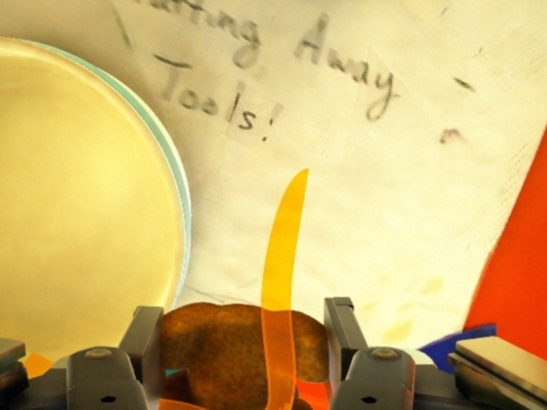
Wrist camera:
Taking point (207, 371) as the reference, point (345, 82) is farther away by 98 millimeters.
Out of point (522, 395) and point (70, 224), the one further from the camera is point (70, 224).
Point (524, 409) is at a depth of 119 millimeters.
